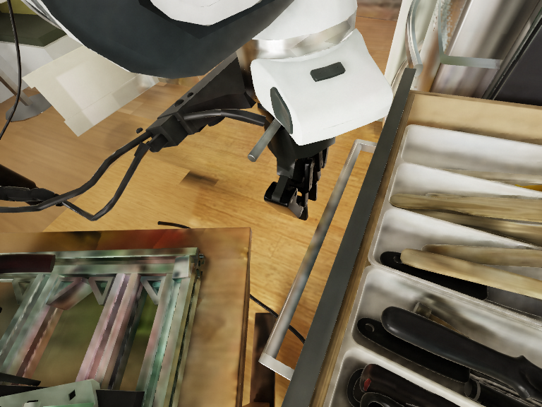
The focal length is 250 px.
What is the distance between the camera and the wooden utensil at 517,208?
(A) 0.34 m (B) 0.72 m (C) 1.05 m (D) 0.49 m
A
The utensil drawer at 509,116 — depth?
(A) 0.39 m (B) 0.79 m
A
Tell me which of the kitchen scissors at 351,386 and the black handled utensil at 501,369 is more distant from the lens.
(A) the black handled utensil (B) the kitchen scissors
B
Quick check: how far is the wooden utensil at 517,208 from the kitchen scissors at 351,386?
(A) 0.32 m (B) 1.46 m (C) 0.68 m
A
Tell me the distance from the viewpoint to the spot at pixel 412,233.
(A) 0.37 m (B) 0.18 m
A
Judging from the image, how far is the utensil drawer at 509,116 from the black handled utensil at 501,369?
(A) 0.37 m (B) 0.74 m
A
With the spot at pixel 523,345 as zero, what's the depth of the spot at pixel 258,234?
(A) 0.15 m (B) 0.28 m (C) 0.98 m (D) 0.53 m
C
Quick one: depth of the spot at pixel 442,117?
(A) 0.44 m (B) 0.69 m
A
